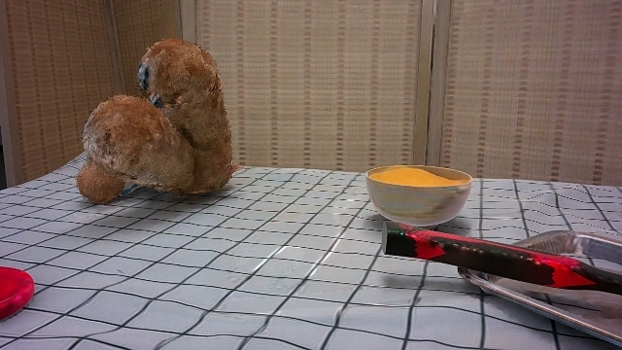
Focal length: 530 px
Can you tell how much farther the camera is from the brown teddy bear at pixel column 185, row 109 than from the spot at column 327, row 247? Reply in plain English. Around 8.9 centimetres, I think.
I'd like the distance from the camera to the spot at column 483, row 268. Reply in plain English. Depth: 39.2 centimetres.
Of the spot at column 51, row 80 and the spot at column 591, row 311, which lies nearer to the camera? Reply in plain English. The spot at column 591, row 311 is in front.
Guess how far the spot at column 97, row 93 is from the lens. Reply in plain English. Looks like 130.6 centimetres.
